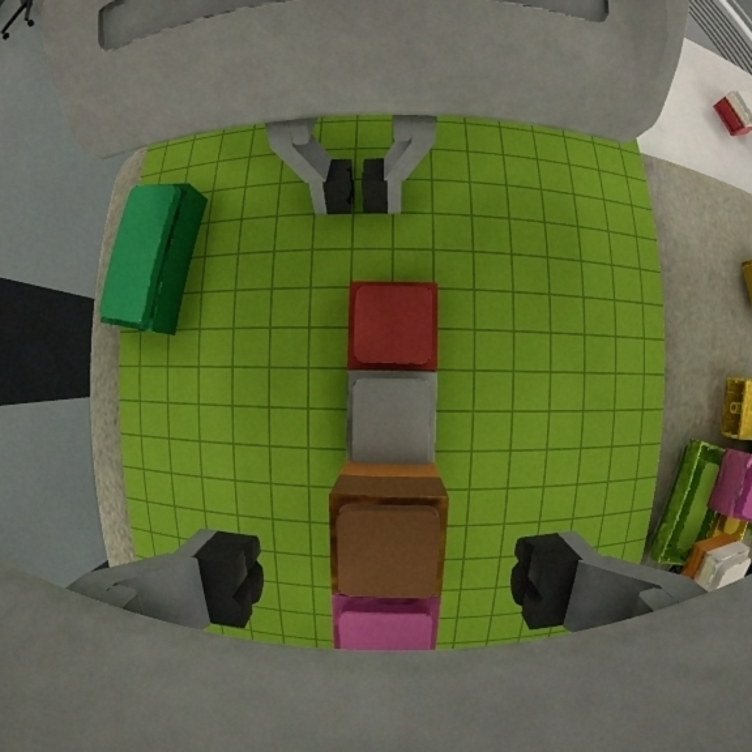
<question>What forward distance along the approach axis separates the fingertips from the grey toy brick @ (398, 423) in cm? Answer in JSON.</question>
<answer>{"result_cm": 4.6}</answer>
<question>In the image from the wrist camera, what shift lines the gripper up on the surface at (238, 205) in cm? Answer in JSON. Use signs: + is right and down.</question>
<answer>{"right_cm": -6.5, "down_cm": -11.7}</answer>
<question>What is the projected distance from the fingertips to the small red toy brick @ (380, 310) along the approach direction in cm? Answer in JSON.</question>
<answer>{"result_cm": 4.7}</answer>
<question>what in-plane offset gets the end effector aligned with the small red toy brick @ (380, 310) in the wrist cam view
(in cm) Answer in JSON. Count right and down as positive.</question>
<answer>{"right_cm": -0.2, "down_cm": -6.6}</answer>
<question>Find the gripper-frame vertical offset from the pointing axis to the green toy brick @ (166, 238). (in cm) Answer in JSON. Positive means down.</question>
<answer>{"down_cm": -9.9}</answer>
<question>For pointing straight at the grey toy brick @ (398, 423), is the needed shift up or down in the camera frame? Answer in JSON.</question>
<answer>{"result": "up"}</answer>
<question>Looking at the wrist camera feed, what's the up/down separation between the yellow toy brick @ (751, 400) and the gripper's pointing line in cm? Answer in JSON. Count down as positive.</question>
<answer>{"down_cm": -3.1}</answer>
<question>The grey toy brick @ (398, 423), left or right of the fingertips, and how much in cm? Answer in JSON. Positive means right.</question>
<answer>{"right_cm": 0.4}</answer>
